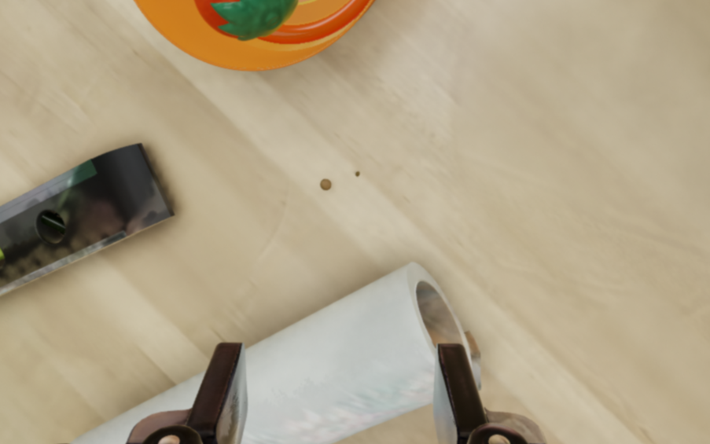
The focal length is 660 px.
camera-to-point at (118, 49) distance - 33 centimetres.
farther one between the point at (633, 190) and the point at (226, 126) - The point at (226, 126).
distance between the point at (633, 190) and the point at (113, 138) - 25 centimetres.
the point at (204, 440) depth - 14 centimetres.
the point at (588, 281) distance from viewpoint - 29 centimetres.
camera-to-point at (113, 138) distance - 34 centimetres.
